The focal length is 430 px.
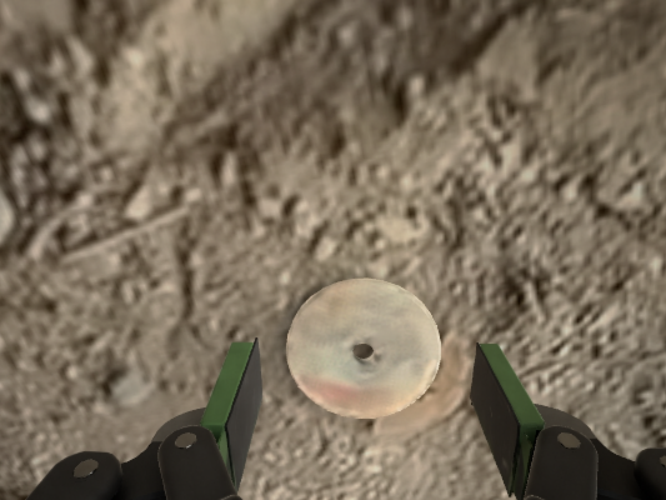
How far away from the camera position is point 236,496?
0.254 feet

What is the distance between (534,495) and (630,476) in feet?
0.091

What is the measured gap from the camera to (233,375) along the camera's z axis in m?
0.119

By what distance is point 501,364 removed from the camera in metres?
0.121

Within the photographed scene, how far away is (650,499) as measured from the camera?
84 millimetres

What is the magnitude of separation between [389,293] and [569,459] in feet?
0.241

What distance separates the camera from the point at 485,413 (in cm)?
12.5

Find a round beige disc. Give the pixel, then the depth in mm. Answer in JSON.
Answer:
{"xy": [316, 354], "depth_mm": 157}

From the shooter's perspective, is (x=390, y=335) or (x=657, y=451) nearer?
(x=657, y=451)

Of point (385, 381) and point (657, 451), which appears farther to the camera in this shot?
point (385, 381)

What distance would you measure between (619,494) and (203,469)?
8.5 centimetres

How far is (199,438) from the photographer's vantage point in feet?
0.312

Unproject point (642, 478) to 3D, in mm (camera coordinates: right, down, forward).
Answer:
(63, 47, 85)

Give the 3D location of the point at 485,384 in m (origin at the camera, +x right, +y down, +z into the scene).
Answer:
(0.045, 0.040, 0.124)

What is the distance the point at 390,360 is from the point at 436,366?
17 mm

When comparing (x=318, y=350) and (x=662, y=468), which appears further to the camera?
(x=318, y=350)

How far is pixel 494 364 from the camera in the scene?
12.1 centimetres

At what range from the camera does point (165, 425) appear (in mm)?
108
